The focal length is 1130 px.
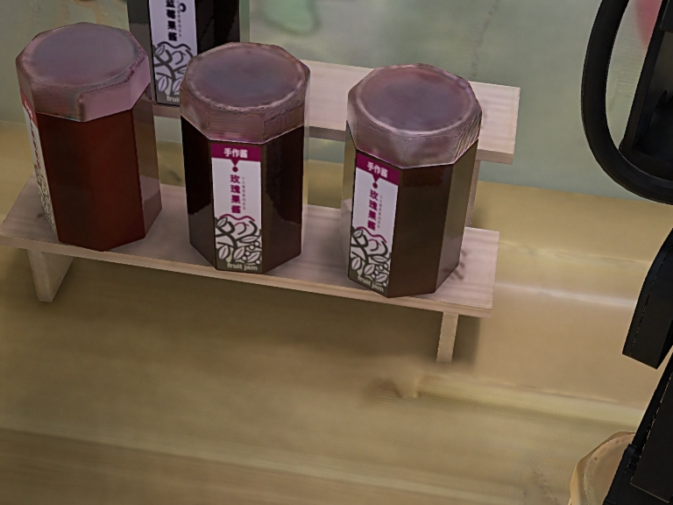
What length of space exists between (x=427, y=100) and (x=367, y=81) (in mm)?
34

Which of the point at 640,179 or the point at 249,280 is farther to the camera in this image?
the point at 249,280

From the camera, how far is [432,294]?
25.36 inches

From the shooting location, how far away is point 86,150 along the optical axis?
1.989 ft

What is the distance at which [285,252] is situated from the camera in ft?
2.133

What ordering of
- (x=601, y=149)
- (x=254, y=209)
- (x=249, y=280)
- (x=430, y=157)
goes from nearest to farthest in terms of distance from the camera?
(x=601, y=149) < (x=430, y=157) < (x=254, y=209) < (x=249, y=280)

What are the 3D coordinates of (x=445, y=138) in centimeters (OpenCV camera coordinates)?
(5.4, -5.7, 56.6)

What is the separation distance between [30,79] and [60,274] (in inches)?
6.30

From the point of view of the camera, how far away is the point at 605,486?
0.478 meters

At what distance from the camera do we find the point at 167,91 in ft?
2.157

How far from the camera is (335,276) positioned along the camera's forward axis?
0.652 metres

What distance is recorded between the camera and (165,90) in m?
0.657

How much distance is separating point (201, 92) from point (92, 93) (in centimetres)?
5.6

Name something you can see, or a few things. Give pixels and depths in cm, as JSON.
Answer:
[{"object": "red jam jar", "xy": [91, 204], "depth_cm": 63.3}, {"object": "dark jam jar", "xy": [426, 216], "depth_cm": 60.0}]

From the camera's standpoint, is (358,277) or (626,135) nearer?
(626,135)

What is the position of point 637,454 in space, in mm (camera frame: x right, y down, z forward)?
(103, 69, 389)

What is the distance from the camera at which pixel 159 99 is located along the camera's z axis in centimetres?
66.2

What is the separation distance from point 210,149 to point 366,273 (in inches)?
4.54
